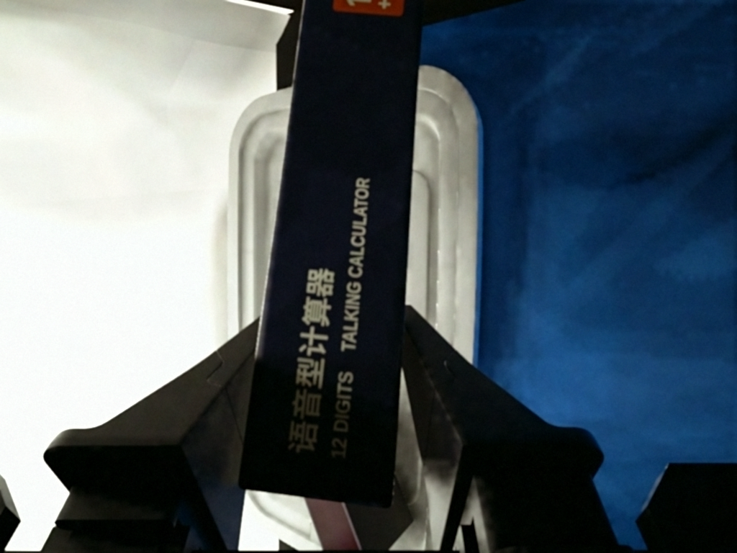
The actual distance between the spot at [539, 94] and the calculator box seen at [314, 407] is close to 24.5 cm.
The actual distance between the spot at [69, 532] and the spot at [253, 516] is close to 37.4 cm.
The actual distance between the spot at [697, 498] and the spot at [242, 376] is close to 9.8 cm.
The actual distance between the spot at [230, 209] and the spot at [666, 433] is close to 35.9 cm.
